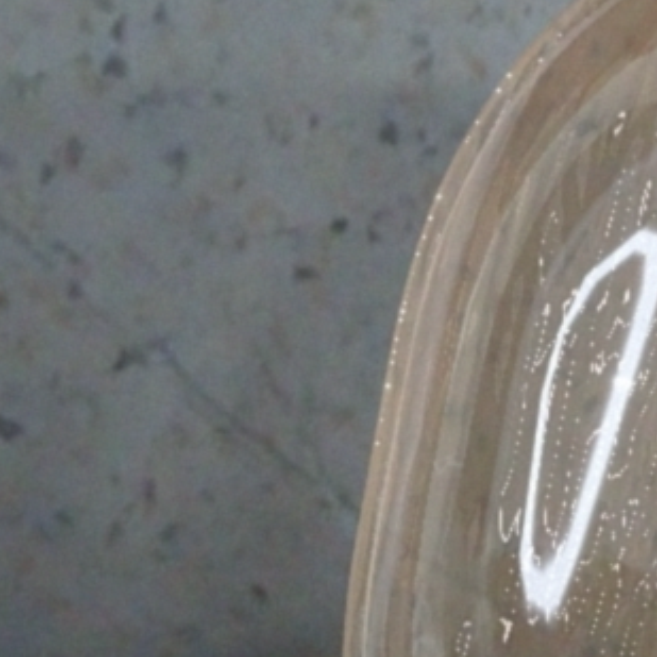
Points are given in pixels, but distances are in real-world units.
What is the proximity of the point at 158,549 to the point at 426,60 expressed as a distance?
68 mm

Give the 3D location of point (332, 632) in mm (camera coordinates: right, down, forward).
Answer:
(1, 39, 105)

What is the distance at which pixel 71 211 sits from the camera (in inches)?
3.91

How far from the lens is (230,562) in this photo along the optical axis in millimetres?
103

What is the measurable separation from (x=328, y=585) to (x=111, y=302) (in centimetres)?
4.4

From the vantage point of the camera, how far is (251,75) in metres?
0.101

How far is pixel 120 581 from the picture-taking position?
101 mm

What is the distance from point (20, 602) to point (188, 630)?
0.020m

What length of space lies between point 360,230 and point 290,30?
0.081ft

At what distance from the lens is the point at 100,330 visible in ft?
0.328

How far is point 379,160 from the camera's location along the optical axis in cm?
10.4

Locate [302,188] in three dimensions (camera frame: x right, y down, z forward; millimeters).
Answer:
(-3, -17, 102)

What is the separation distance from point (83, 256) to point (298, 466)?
35 millimetres

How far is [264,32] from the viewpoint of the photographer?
0.332ft

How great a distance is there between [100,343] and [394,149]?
1.66 inches

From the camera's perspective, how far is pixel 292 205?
102 mm

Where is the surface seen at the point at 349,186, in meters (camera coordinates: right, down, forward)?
(0.003, -0.017, 0.103)

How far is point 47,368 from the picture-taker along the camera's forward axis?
0.326ft
